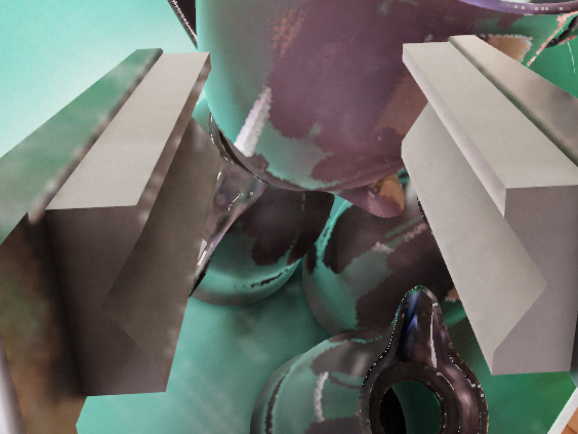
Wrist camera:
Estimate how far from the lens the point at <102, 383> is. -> 0.068 m
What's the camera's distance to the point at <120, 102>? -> 0.088 m
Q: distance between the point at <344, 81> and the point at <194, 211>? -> 0.130 m
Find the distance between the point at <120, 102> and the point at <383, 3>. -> 0.112 m
